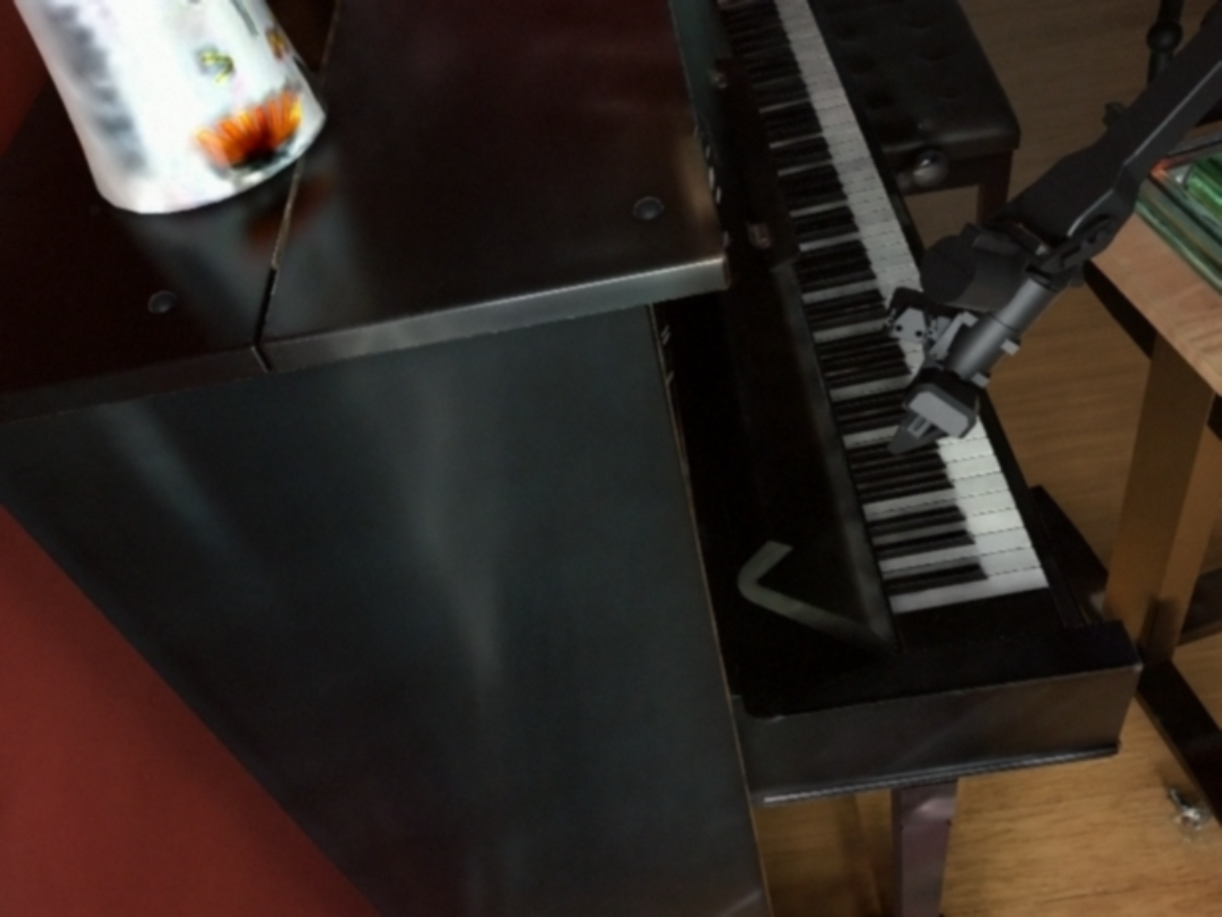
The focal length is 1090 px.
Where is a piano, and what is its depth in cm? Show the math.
Pixel: (468, 195)
Endpoints: (297, 189), (695, 115)
Apparent span = √((695 - 297)² + (189 - 115)²) = 405 px
Physical span ≈ 21.6 cm
Depth = focal length · physical span / apparent span = 1090 · 21.6 / 405 = 58.1 cm
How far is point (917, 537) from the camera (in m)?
1.05
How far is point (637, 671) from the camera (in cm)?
75.3
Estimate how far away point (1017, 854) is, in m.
1.56
